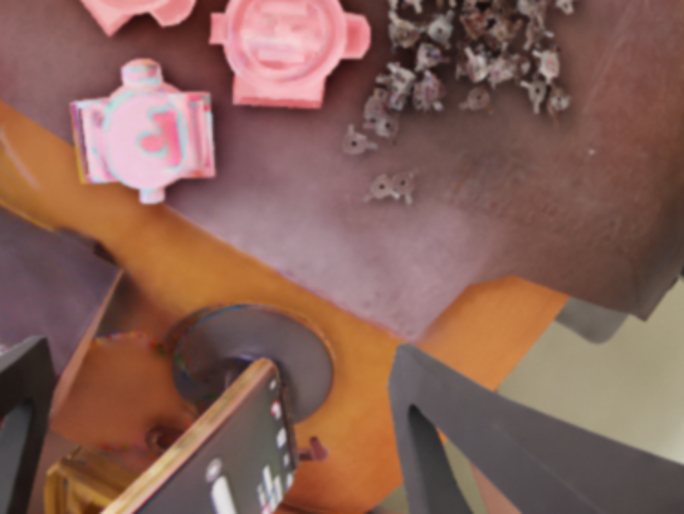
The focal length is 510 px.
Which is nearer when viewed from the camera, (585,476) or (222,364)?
(585,476)

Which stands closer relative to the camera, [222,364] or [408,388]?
[408,388]

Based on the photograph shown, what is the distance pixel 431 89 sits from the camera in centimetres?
19.0

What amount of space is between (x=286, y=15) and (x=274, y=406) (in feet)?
0.488

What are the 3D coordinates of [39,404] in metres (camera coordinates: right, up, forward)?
(-0.063, -0.035, 0.096)

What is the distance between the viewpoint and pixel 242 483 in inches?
7.01

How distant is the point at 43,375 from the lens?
0.099m

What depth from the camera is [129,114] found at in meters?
0.177

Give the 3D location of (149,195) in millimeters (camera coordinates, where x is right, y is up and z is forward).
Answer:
(-78, 24, 197)

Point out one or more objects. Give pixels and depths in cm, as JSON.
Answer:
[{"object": "smartphone", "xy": [220, 476], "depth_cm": 16.4}]

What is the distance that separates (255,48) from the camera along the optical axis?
179mm

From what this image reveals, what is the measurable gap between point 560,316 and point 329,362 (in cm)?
70.3

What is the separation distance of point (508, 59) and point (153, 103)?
0.144 m

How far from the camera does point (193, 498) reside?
5.92 inches

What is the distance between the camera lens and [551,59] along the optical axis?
0.193 m

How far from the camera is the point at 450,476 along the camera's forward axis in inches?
4.06

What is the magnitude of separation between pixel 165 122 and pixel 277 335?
0.364 ft
